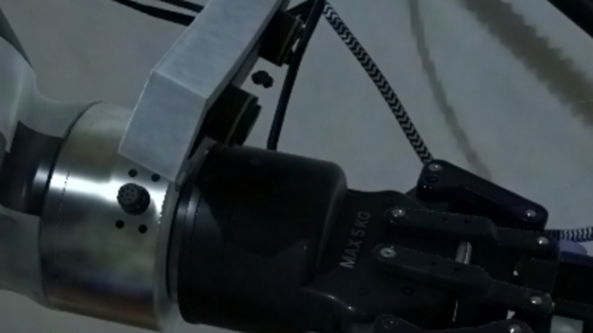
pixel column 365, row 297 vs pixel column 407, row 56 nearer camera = pixel column 365, row 297
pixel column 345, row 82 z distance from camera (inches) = 30.6
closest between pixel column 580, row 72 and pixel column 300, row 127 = pixel column 580, row 72
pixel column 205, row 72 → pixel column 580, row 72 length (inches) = 13.3
